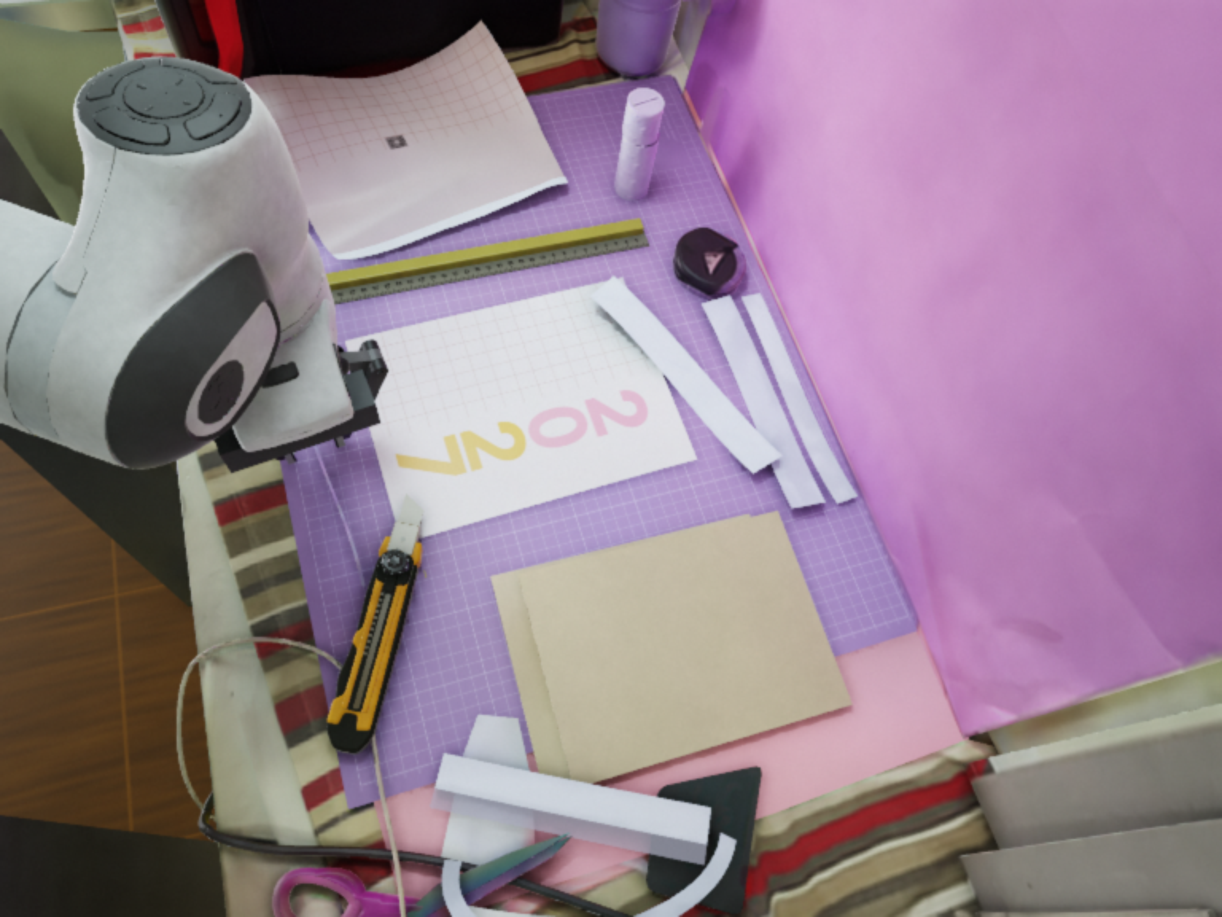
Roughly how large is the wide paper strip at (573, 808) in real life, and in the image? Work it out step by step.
Physical span ~ 18.8 cm
Edge pixels: (436, 781), (707, 836)
Span in pixels = sqrt((707 - 436)**2 + (836 - 781)**2) = 277 px
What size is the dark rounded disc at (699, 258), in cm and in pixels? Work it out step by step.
Physical span ~ 6.7 cm
Edge pixels: (674, 246), (741, 280)
Span in pixels = sqrt((741 - 674)**2 + (280 - 246)**2) = 75 px
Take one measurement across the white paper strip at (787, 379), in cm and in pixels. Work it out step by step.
Physical span ~ 20.9 cm
Edge pixels: (747, 296), (845, 501)
Span in pixels = sqrt((845 - 747)**2 + (501 - 296)**2) = 227 px
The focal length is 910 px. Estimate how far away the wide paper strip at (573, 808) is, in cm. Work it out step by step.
Depth = focal length * physical span / span in pixels = 910 * 18.8 / 277 = 61.8 cm
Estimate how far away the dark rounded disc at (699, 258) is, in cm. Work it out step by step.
Depth = focal length * physical span / span in pixels = 910 * 6.7 / 75 = 81.3 cm
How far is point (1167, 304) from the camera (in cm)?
44.7
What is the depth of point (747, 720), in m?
0.66
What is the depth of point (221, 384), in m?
0.41
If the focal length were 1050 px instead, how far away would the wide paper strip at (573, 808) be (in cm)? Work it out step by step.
Depth = focal length * physical span / span in pixels = 1050 * 18.8 / 277 = 71.3 cm
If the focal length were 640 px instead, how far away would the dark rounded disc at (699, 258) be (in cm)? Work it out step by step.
Depth = focal length * physical span / span in pixels = 640 * 6.7 / 75 = 57.2 cm
